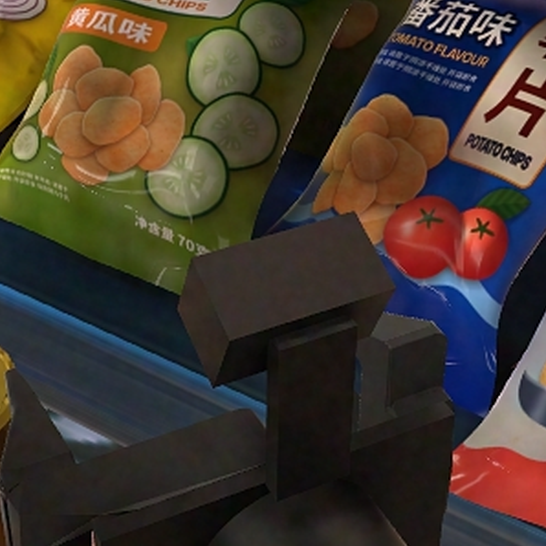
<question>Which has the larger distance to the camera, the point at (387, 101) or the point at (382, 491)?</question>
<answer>The point at (387, 101)</answer>
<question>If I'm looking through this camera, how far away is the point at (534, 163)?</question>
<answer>22.1 inches</answer>
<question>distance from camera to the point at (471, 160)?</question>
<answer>22.2 inches</answer>
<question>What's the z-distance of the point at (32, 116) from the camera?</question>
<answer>26.1 inches</answer>
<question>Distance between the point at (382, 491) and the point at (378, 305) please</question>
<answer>3.1 inches</answer>
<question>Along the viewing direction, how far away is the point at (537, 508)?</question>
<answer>20.2 inches</answer>
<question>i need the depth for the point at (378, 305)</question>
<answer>11.8 inches</answer>
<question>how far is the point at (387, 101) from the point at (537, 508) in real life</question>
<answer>7.9 inches</answer>
